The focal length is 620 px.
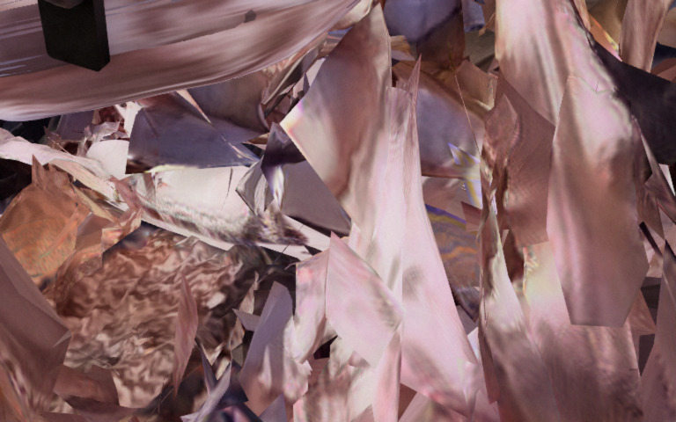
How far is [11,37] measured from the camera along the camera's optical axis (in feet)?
0.79

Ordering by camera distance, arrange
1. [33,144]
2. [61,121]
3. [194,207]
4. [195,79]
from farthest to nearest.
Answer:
1. [61,121]
2. [33,144]
3. [194,207]
4. [195,79]

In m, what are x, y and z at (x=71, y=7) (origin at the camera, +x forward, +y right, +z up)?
(0.206, -0.089, 0.068)

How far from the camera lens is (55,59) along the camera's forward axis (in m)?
0.24

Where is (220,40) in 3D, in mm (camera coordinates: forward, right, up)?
(219, -42, 60)

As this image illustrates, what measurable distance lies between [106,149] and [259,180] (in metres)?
0.15

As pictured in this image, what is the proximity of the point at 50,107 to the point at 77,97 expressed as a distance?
0.061ft

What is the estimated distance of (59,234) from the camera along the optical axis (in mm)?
376

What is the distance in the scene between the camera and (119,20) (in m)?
0.22

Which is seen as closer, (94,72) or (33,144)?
(94,72)

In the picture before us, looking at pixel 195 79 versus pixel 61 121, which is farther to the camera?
pixel 61 121

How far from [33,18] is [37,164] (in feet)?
0.38

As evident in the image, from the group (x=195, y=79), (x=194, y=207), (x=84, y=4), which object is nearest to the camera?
(x=84, y=4)

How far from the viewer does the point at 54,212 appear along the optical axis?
1.197ft

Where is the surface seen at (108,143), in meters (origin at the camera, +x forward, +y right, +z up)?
(0.434, -0.161, 0.047)

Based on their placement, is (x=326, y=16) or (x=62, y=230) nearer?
(x=326, y=16)

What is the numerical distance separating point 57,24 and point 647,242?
221mm

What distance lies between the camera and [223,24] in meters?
0.21

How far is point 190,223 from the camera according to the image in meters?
0.38

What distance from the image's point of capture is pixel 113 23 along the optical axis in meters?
0.23

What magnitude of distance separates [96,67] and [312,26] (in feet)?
0.27

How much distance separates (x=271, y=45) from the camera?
22.3cm

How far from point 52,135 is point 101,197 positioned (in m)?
0.09
